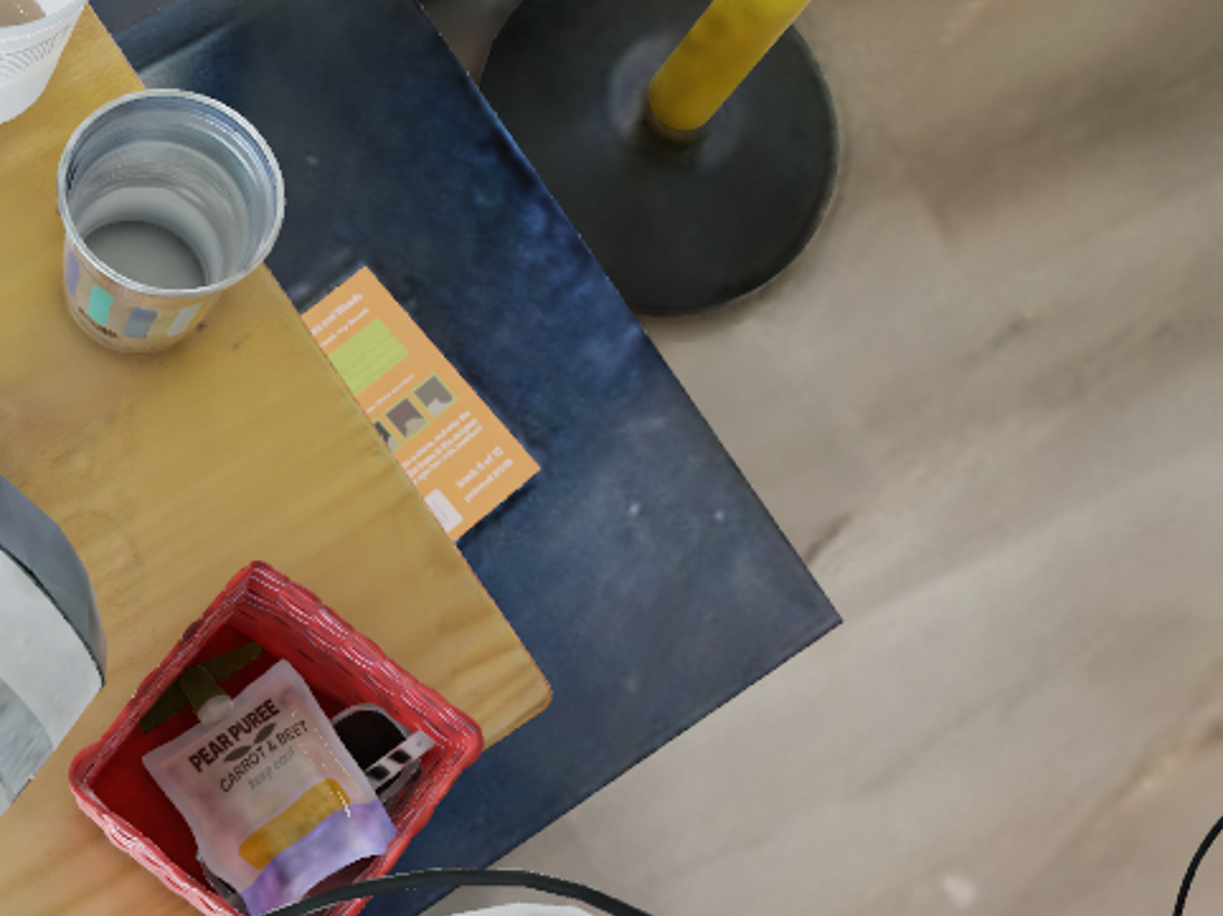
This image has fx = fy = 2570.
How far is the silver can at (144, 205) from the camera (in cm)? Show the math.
Actual span: about 9.5 cm
Opposite edges: (73, 134), (227, 288)
Span in pixels = sqrt((227 - 73)^2 + (288 - 134)^2) = 218 px
Depth = focal length * actual span / span in pixels = 2570 * 9.5 / 218 = 112.0 cm
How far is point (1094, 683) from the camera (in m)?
2.32
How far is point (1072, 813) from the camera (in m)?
2.28
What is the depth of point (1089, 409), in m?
2.40
